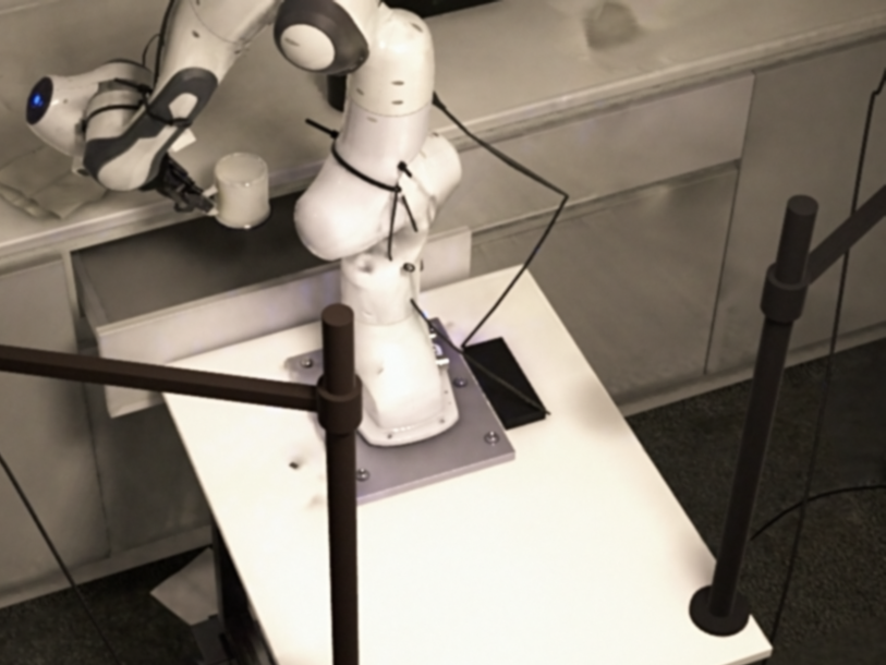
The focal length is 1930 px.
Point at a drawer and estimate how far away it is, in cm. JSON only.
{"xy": [664, 129], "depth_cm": 322.7}
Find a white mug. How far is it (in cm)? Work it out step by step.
Location: (234, 174)
Edge pixels: (236, 152), (236, 230)
Apparent size = 230 - 152 = 78 px
Real size ~ 11.6 cm
Distance from the camera = focal length * real size / apparent size = 1930 * 11.6 / 78 = 287.0 cm
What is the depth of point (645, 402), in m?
3.82
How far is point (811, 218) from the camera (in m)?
2.04
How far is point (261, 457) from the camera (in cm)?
277.2
